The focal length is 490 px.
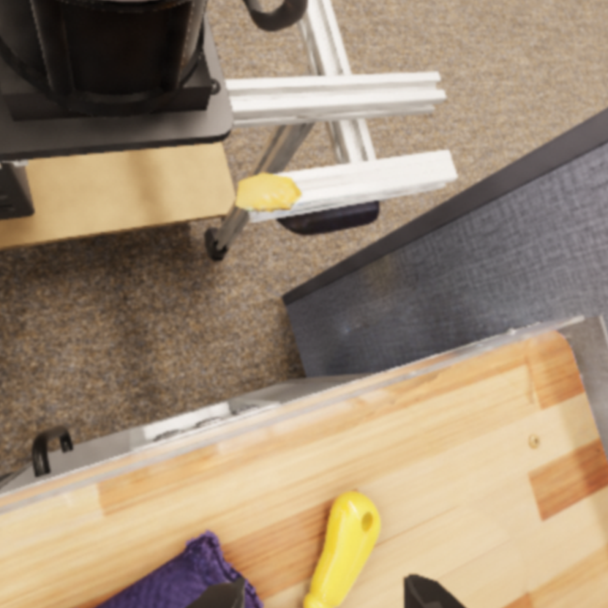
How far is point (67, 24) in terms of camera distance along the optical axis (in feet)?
0.54

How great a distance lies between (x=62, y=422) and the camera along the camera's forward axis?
68.3 centimetres

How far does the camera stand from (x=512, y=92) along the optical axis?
1075mm

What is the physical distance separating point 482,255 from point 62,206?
0.46 m

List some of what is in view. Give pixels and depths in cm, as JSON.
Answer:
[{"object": "knife", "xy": [338, 561], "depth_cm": 22.8}]

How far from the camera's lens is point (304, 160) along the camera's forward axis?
34.36 inches

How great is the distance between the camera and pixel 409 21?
101.0 centimetres

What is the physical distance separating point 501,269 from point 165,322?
0.52 m

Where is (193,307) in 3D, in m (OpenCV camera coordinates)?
(-0.171, 0.005, 0.766)

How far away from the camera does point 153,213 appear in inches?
23.57

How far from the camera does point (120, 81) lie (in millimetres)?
198

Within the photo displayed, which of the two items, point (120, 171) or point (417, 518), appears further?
point (120, 171)

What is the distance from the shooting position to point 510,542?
0.906 feet

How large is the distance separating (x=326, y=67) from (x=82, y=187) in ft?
1.24

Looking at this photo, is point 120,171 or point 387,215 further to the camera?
point 387,215

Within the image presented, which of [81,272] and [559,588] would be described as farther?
[81,272]

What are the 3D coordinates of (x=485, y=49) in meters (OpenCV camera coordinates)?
(0.408, -0.571, 1.070)

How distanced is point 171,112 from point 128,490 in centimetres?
17.8
